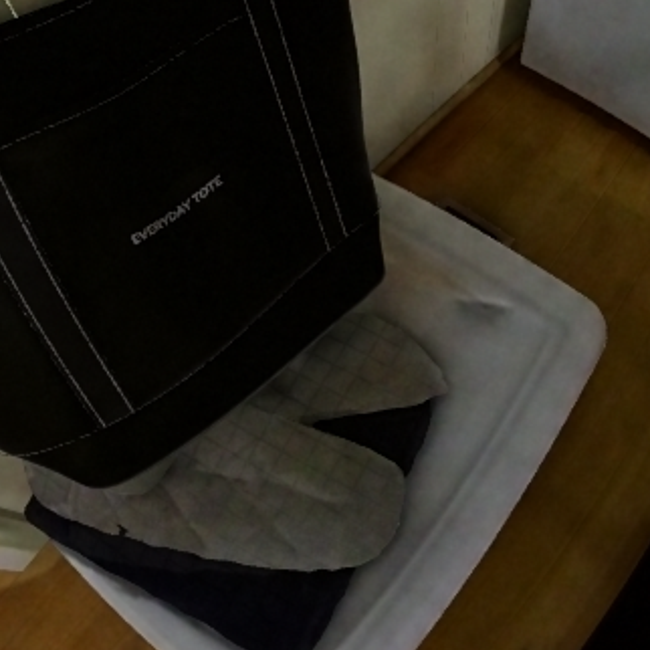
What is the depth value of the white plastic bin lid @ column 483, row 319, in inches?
23.4 inches
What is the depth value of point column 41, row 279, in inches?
12.7 inches
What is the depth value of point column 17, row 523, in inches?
23.1 inches
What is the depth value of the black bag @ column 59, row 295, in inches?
13.1 inches
